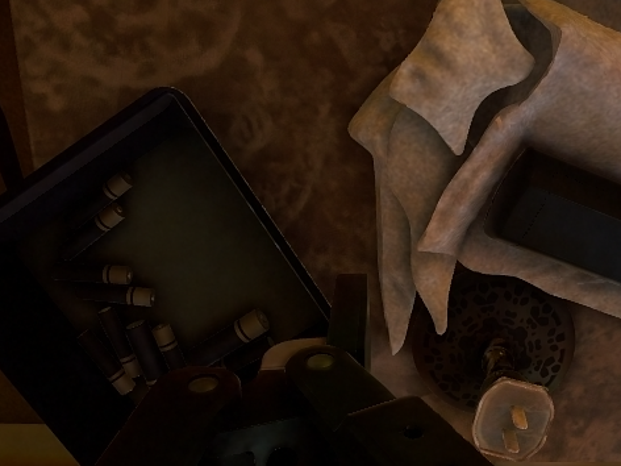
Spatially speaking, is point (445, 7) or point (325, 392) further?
point (445, 7)

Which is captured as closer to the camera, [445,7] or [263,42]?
[445,7]

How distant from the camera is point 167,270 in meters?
0.434

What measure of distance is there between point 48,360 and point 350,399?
0.361m

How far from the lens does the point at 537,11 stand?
12.09 inches

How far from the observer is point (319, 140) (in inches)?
15.98

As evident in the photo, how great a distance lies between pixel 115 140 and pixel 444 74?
0.564ft

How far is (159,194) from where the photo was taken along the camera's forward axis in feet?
1.386

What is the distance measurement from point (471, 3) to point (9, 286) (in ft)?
0.968

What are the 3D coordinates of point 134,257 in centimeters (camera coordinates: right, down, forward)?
(-9.9, 1.4, 43.5)

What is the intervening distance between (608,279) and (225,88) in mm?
225

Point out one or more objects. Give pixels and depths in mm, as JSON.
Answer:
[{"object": "pale octagonal plate", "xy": [522, 410], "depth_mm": 333}, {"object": "battery", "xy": [205, 349], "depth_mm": 430}]

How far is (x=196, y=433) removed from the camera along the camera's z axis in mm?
105

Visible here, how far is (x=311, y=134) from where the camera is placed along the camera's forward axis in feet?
1.331

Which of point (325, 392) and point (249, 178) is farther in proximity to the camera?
point (249, 178)

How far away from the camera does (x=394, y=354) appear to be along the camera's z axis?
0.416 meters

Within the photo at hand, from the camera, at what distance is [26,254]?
17.44 inches

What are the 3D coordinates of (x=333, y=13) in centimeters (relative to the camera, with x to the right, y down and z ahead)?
(1.3, -11.3, 38.8)
